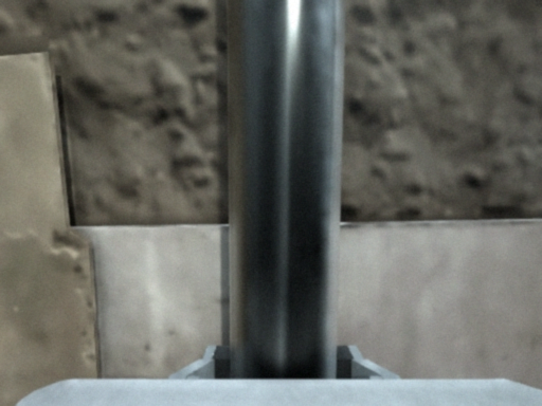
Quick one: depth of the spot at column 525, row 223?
Approximately 194 mm.
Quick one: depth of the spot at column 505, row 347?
Approximately 203 mm.
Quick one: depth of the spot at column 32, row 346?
Approximately 191 mm.
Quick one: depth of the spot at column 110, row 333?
Approximately 201 mm.
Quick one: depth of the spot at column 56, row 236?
Approximately 184 mm.
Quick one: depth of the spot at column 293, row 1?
Approximately 123 mm.
